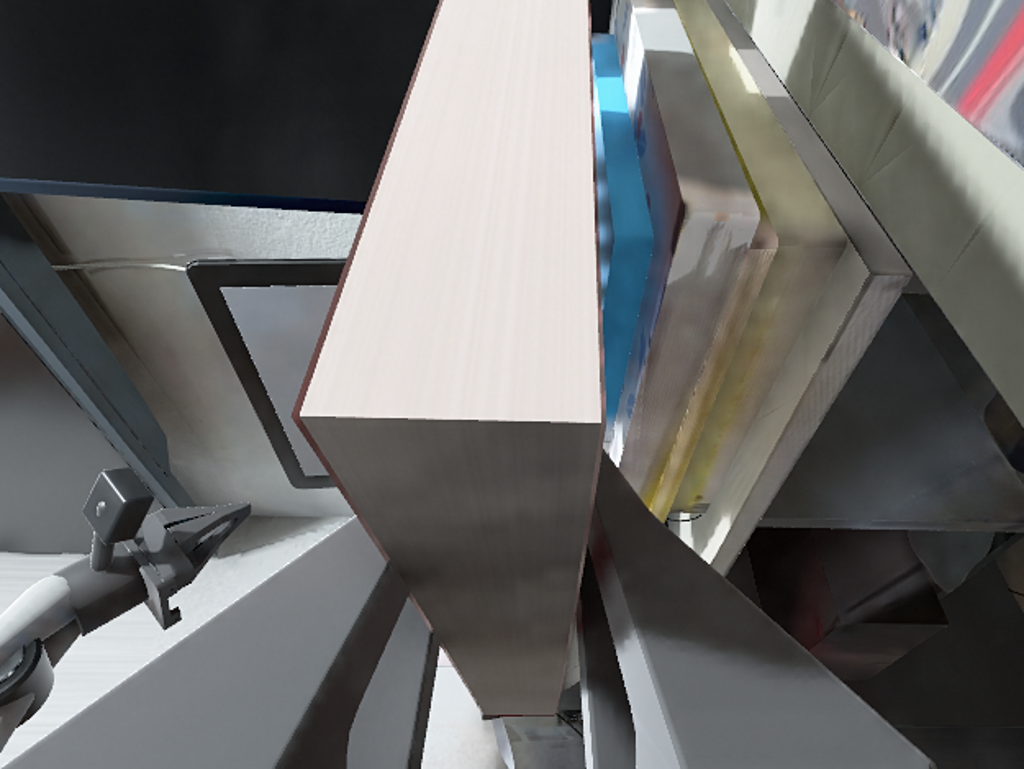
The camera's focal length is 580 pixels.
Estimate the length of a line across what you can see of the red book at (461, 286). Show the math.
True span ~ 2.2 cm
Edge pixels: (337, 286), (601, 286)
Apparent span = 601 - 337 = 264 px
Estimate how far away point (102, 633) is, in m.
0.94
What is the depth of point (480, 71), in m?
0.07
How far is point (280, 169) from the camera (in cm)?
33.0
